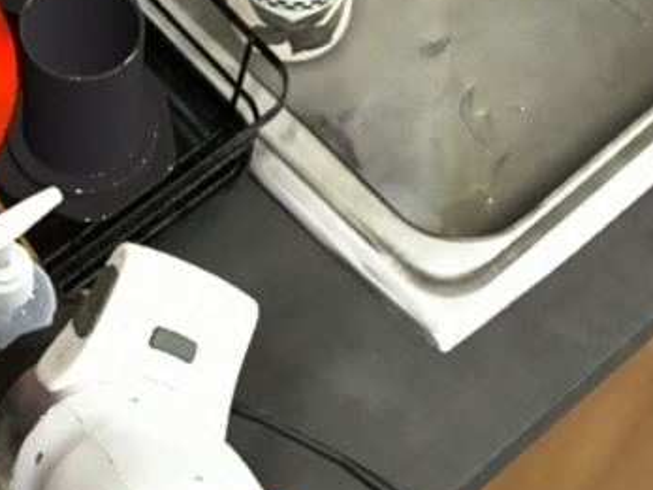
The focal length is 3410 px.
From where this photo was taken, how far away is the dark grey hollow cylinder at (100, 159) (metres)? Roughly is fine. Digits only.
1.8
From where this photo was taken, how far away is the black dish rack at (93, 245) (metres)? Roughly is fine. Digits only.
1.7
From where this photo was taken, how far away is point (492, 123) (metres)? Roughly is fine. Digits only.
2.1
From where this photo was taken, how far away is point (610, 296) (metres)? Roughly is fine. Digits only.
1.9
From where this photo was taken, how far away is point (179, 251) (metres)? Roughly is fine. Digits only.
1.9
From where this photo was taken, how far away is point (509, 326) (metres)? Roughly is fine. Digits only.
1.9
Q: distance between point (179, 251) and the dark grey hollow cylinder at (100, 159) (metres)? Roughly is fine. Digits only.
0.1
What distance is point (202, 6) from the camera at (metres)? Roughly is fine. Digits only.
2.1
